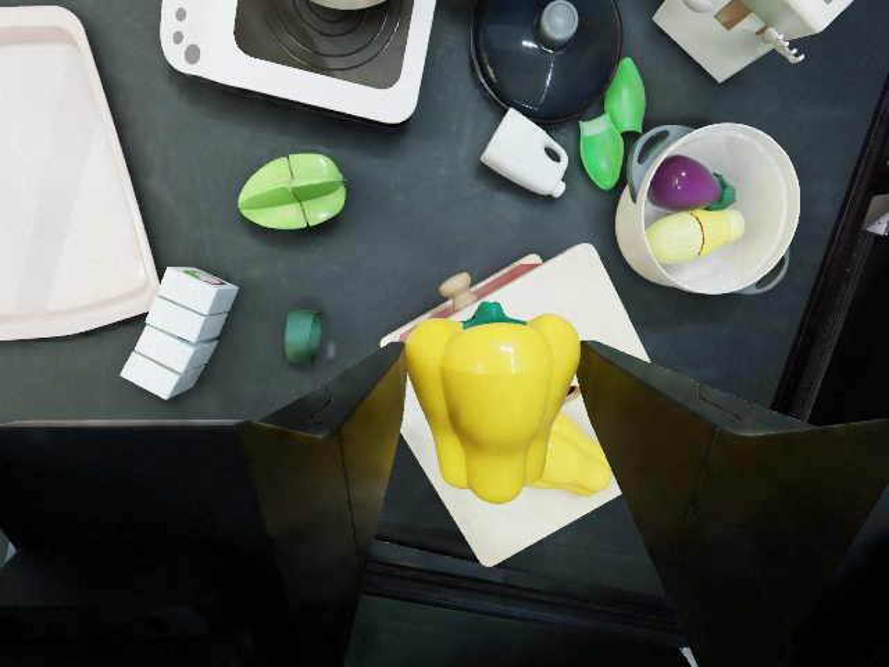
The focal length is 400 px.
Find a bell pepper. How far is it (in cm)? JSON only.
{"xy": [481, 424], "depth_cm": 9.8}
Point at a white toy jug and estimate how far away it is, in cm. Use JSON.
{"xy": [518, 143], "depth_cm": 29.3}
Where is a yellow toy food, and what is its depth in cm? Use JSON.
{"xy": [717, 223], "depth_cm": 30.0}
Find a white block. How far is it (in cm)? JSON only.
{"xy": [177, 318], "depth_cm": 28.6}
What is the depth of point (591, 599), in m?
0.383
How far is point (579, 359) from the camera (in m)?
0.108
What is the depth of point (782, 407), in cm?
36.2
